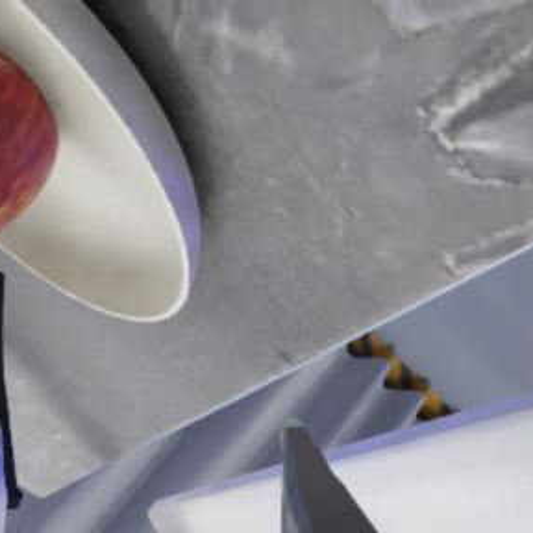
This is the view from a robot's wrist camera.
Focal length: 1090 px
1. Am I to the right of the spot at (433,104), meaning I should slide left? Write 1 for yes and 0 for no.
0
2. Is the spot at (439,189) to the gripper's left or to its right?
Right.
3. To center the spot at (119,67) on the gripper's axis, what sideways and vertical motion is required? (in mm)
21 mm to the left / 20 mm down.
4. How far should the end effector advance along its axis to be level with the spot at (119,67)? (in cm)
20.5 cm.
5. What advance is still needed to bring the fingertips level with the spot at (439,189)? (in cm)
15.7 cm.
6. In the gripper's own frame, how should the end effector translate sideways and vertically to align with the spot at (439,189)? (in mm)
68 mm to the right / 38 mm down.
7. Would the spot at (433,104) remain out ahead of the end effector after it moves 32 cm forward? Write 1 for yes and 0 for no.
0
